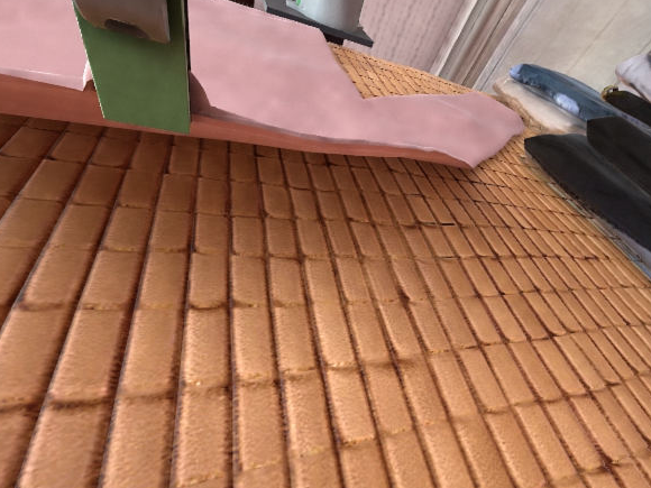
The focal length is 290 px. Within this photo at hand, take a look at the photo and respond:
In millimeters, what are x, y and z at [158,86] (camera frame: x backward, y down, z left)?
(-86, -45, 47)

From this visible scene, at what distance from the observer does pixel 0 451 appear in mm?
96

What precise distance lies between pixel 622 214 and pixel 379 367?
37.1 centimetres

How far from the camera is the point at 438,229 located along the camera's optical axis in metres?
0.25

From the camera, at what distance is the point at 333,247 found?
204mm

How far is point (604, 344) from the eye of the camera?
0.21m

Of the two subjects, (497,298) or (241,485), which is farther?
(497,298)

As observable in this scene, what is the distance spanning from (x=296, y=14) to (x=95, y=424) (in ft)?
2.47

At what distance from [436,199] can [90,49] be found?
26.3 cm

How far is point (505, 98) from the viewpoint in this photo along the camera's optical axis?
657 mm

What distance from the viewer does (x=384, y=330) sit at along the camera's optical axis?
172mm

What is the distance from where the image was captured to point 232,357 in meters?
0.14

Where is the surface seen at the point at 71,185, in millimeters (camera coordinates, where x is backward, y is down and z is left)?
(-179, -34, 152)

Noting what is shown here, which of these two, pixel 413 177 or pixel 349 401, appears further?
pixel 413 177

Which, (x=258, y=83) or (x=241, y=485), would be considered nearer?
(x=241, y=485)

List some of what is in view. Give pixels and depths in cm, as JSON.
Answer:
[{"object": "folded light grey garment", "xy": [640, 74], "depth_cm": 38.1}, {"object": "folded black garment", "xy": [626, 147], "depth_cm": 34.7}]

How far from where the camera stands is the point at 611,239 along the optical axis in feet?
1.14

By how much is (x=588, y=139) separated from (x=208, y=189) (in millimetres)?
507
